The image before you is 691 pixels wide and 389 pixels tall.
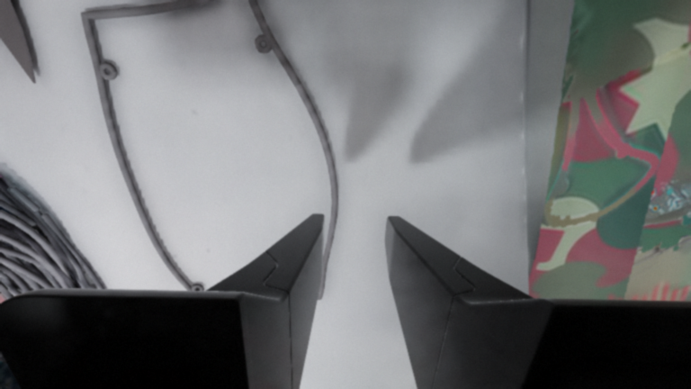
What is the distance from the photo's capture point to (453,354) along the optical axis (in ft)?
0.20

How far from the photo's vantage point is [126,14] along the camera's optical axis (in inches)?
4.20

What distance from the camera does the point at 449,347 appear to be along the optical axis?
0.208 feet

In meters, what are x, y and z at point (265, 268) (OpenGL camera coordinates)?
(-0.017, -0.016, -0.068)

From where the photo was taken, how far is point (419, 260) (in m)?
0.08

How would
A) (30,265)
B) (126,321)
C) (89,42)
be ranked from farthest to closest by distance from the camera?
(30,265), (89,42), (126,321)

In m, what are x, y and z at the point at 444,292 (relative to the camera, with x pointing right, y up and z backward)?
(0.020, -0.020, -0.065)

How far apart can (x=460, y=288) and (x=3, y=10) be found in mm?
160

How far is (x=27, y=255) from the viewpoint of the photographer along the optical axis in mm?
134

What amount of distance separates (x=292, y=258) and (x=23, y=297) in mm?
45

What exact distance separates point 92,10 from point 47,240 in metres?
0.10

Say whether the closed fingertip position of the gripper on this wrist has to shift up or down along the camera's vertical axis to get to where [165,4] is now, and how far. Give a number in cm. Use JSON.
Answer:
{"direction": "up", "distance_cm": 7.4}

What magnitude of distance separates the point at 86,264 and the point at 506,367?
17.5 centimetres

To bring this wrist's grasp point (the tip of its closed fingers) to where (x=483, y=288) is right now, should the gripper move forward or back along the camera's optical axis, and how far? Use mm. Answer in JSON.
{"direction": "back", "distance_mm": 49}

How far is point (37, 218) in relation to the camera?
137 millimetres

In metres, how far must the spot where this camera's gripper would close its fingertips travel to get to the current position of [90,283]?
0.13

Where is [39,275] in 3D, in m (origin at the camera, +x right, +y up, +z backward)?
(-0.135, -0.036, -0.143)

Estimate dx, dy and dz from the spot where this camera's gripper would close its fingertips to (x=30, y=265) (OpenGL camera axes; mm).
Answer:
(-140, -19, -28)

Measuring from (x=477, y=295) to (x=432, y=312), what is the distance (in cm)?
1.3

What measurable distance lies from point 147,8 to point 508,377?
5.41 inches

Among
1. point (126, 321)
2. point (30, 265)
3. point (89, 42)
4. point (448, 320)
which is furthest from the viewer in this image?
point (30, 265)

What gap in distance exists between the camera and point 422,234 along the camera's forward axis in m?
0.09

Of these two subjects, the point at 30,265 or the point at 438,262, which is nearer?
the point at 438,262

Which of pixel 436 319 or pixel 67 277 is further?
pixel 67 277

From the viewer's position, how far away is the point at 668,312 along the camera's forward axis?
0.04 meters

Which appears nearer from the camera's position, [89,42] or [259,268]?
[259,268]

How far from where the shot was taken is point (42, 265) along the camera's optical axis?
13.8cm
